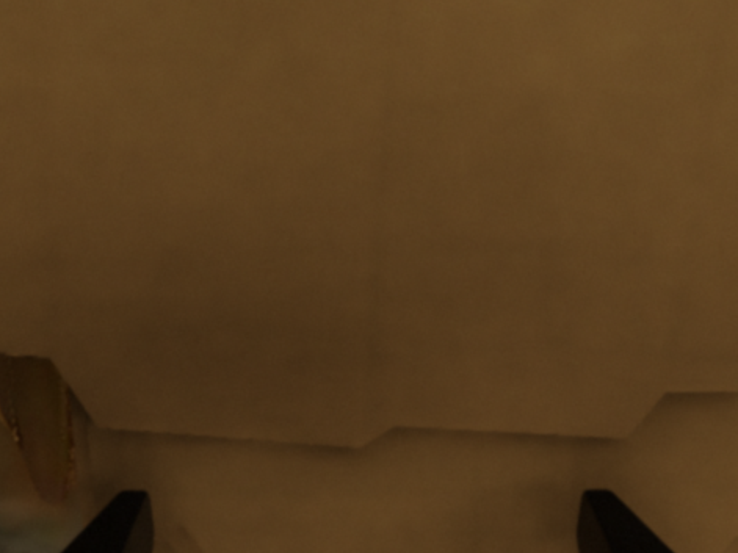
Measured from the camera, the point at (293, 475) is 14cm away.
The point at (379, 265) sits 12cm from the camera.
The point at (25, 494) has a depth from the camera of 19cm.
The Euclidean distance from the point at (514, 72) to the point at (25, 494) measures 14cm.
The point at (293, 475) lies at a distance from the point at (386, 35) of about 7cm.
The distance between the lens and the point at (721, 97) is 11cm.
